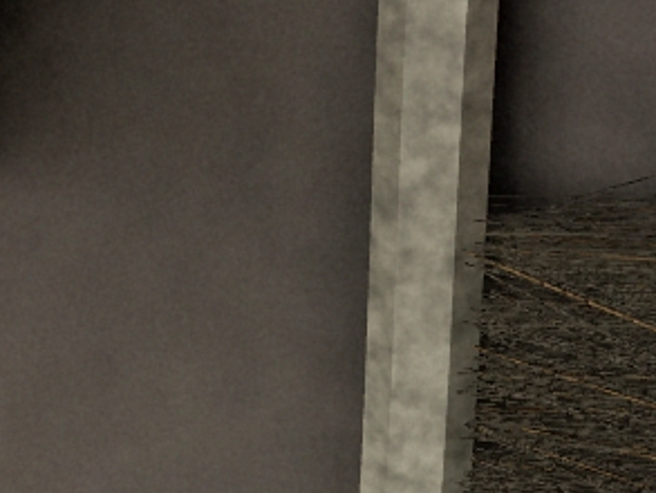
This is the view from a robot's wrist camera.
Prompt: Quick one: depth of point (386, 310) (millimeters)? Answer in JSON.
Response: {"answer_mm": 175}

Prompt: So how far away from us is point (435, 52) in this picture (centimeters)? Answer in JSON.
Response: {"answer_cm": 17}

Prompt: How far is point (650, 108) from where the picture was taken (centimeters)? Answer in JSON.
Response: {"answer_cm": 18}

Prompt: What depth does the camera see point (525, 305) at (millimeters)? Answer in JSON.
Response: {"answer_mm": 174}

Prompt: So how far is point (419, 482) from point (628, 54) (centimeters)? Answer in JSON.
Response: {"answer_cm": 5}

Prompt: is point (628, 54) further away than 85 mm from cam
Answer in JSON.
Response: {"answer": true}

